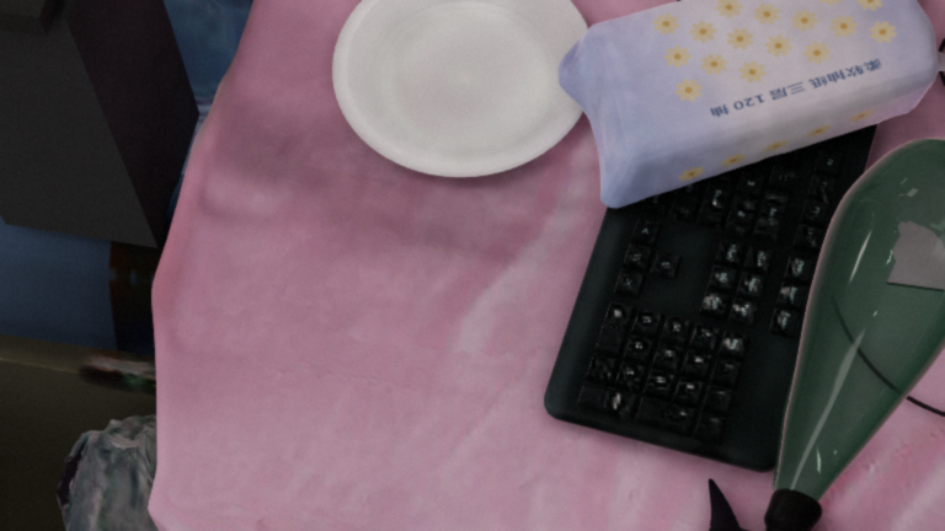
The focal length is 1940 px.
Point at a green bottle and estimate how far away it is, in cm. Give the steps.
Pixel: (885, 346)
Endpoints: (842, 473), (917, 139)
Size in pixels = sqrt((917 - 842)^2 + (473 - 139)^2) = 342 px
Actual size ≈ 21.6 cm
Depth = focal length * actual size / size in pixels = 1940 * 21.6 / 342 = 122.5 cm
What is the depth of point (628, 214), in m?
1.27
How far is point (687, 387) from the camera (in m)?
1.20
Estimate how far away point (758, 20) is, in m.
1.26
